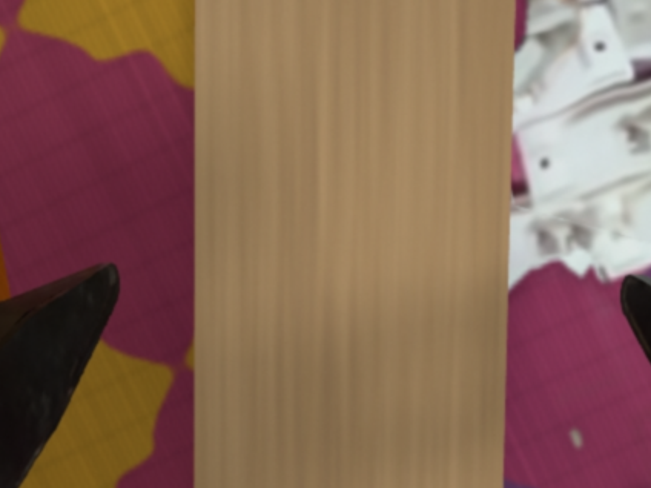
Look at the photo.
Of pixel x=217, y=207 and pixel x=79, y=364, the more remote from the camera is pixel x=217, y=207.
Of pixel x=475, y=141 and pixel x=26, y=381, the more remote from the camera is pixel x=475, y=141.
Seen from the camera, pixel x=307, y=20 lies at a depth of 160 millimeters.
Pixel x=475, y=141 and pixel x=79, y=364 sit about 102 millimeters from each other.
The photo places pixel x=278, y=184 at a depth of 161 millimeters.
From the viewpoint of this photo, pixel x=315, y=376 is 163 millimeters away.
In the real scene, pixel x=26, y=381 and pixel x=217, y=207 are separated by 76 millimeters, point to point.
